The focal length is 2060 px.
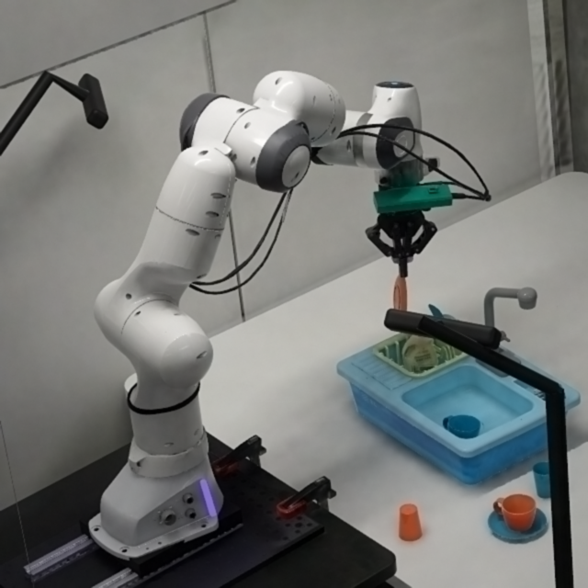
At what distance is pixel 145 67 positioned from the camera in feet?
12.43

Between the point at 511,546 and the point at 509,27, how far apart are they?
1.33 meters

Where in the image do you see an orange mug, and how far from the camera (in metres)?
(522, 520), 3.447 metres

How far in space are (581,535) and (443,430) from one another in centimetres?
30.6

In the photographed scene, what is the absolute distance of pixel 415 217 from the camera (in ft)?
11.93

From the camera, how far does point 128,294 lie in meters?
3.17

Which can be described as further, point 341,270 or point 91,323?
point 341,270

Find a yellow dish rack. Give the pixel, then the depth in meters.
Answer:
(445,350), 3.831 meters

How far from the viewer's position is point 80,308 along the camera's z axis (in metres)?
3.90

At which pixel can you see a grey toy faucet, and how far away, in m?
(527, 300), 3.578 m

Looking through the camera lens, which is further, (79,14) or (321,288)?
(321,288)

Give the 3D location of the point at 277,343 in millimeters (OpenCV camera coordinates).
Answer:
(-32, 97, 4082)

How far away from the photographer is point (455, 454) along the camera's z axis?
3575 mm

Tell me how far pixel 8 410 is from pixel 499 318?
38.55 inches

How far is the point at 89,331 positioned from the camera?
3.93 m

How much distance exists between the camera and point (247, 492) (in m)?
3.43

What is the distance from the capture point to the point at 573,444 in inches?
144.93

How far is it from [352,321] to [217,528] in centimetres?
91.3

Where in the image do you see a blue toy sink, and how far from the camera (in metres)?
[502,404], 3.722 metres

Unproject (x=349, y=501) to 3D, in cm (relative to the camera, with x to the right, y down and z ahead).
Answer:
(9.7, 36.2, 359.8)

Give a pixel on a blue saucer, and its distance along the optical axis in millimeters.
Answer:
(499, 525), 3489 millimeters

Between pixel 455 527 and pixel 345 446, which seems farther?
pixel 345 446
